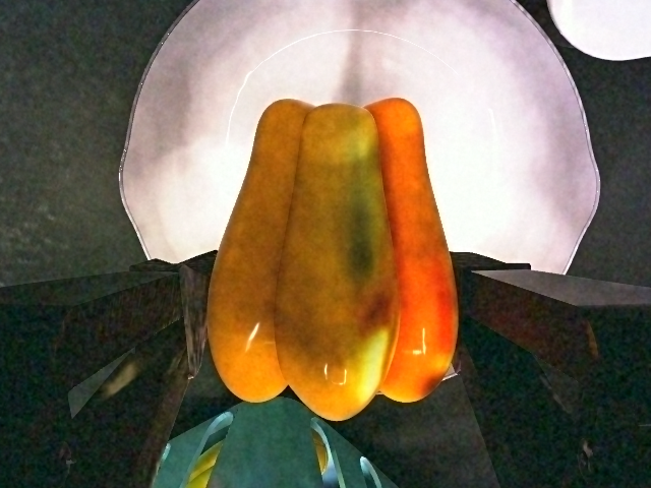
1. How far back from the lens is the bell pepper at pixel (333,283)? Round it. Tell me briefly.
The bell pepper at pixel (333,283) appears at a camera distance of 0.11 m.
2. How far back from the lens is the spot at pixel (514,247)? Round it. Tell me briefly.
The spot at pixel (514,247) appears at a camera distance of 0.19 m.
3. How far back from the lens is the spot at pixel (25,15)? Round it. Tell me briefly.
The spot at pixel (25,15) appears at a camera distance of 0.18 m.
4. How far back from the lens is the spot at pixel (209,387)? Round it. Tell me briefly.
The spot at pixel (209,387) appears at a camera distance of 0.25 m.
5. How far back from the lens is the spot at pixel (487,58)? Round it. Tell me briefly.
The spot at pixel (487,58) appears at a camera distance of 0.18 m.
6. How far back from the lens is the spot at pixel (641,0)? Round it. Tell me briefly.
The spot at pixel (641,0) appears at a camera distance of 0.14 m.
